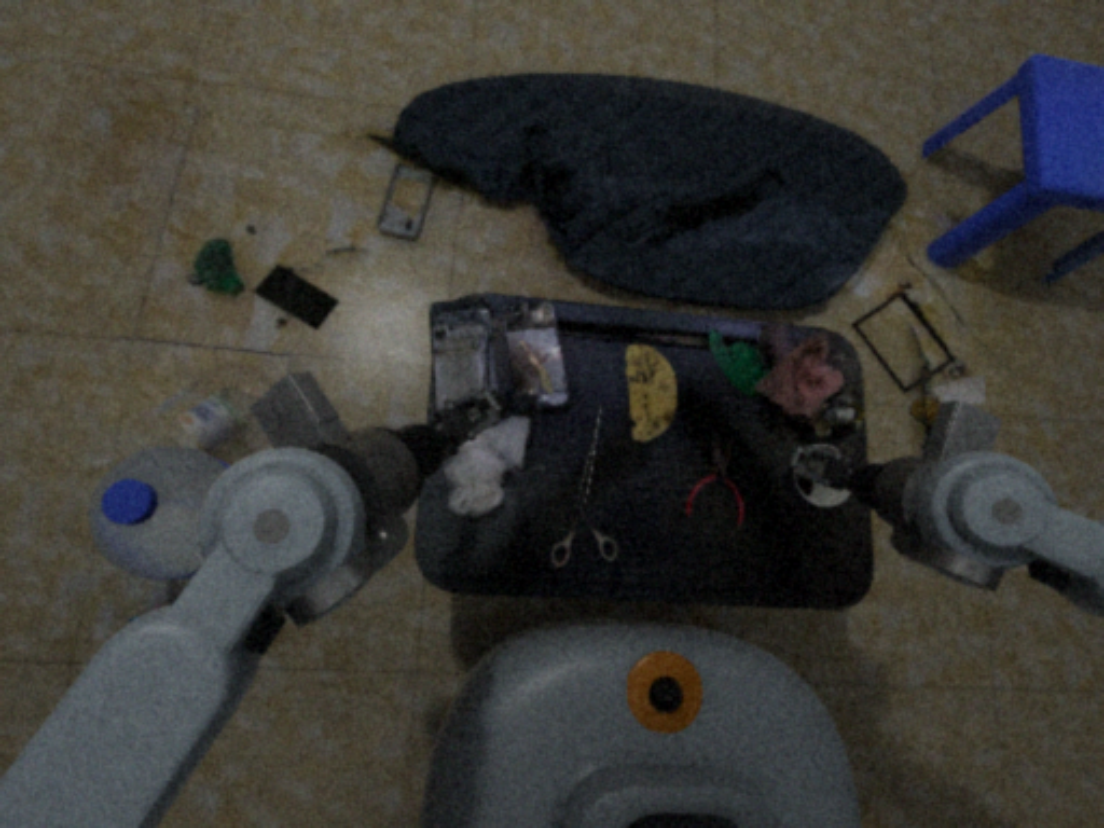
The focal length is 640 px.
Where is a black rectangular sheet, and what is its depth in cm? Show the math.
Position in the image: (309, 300)
Edges: (267, 278), (327, 315)
Size in the image = sqrt((327 - 267)^2 + (315 - 278)^2) = 70 px
Real size ≈ 12.1 cm
Depth = focal length * real size / size in the image = 640 * 12.1 / 70 = 110.6 cm
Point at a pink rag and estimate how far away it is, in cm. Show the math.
Position in the image: (785, 382)
Edges: (769, 372), (842, 378)
Size in the image = sqrt((842 - 769)^2 + (378 - 372)^2) = 73 px
Real size ≈ 10.4 cm
Depth = focal length * real size / size in the image = 640 * 10.4 / 73 = 91.2 cm
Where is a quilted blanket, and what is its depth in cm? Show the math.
Position in the image: (678, 208)
Edges: (394, 128), (881, 237)
Size in the image = sqrt((881 - 394)^2 + (237 - 128)^2) = 499 px
Real size ≈ 94.7 cm
Depth = focal length * real size / size in the image = 640 * 94.7 / 499 = 121.5 cm
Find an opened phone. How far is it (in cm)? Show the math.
Position in the image: (535, 320)
Edges: (527, 302), (544, 409)
Size in the image = sqrt((544 - 527)^2 + (409 - 302)^2) = 108 px
Real size ≈ 15.1 cm
Depth = focal length * real size / size in the image = 640 * 15.1 / 108 = 89.5 cm
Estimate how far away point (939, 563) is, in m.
0.50
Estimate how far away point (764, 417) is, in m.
0.90
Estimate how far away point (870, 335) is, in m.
1.25
